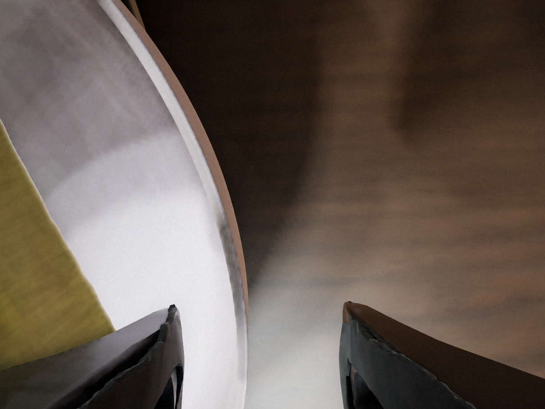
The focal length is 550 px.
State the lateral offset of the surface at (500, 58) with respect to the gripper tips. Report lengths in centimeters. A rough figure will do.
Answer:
5 centimeters right
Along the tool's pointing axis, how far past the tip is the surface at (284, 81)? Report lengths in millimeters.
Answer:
47 millimeters
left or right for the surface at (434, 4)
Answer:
right
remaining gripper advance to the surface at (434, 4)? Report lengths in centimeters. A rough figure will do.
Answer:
4 centimeters
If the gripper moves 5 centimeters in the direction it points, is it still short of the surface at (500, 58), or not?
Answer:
no
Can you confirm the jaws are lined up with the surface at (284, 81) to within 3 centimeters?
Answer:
no
